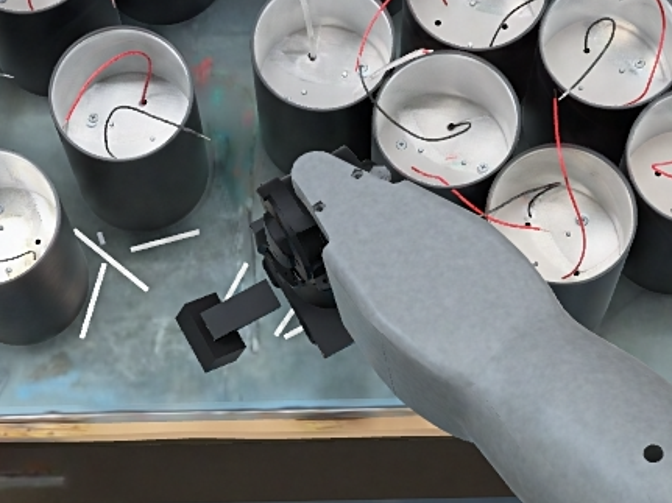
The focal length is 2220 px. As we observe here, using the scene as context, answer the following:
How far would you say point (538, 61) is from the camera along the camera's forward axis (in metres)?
1.46

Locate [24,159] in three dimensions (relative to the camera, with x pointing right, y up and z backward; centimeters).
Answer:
(-20.2, 6.0, -143.0)

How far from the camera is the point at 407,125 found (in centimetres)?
151.3

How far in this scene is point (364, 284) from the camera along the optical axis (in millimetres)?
1241

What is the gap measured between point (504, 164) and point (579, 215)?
0.193 ft

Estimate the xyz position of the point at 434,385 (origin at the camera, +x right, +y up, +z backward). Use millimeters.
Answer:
(54, -74, -1224)

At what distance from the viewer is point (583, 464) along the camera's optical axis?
3.821ft

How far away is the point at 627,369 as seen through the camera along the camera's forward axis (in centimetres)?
119.4

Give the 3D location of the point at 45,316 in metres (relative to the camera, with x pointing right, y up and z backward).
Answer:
(-0.198, -0.045, -1.504)

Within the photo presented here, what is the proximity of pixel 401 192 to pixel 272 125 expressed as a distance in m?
0.26

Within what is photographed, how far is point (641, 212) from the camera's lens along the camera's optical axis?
56.66 inches

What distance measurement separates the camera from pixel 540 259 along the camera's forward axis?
1485 millimetres

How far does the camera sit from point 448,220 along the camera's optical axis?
1.25 m

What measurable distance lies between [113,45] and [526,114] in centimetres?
29.7

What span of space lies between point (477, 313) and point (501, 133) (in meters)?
0.31

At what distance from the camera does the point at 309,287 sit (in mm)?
1391
